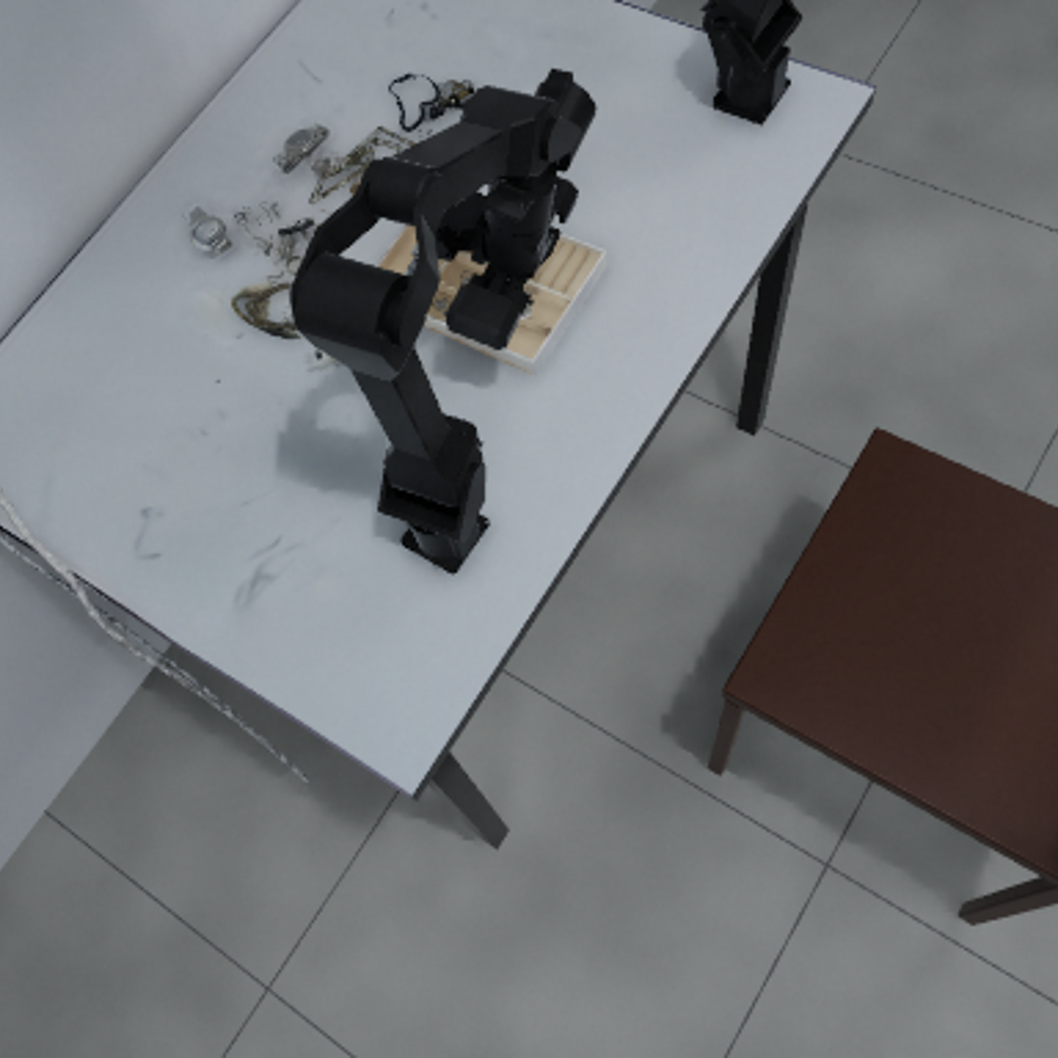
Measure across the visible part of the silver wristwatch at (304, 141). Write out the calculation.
Actual size: about 8.1 cm
Opposite edges: (275, 170), (322, 124)
Size in the image = sqrt((322 - 275)^2 + (170 - 124)^2) = 66 px
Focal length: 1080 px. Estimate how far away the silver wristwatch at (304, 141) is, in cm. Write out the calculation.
Depth = focal length * actual size / size in the image = 1080 * 8.1 / 66 = 132.5 cm
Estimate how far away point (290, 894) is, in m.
1.670
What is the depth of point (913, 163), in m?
2.035
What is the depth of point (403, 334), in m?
0.697
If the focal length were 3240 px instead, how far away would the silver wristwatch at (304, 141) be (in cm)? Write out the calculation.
Depth = focal length * actual size / size in the image = 3240 * 8.1 / 66 = 397.6 cm
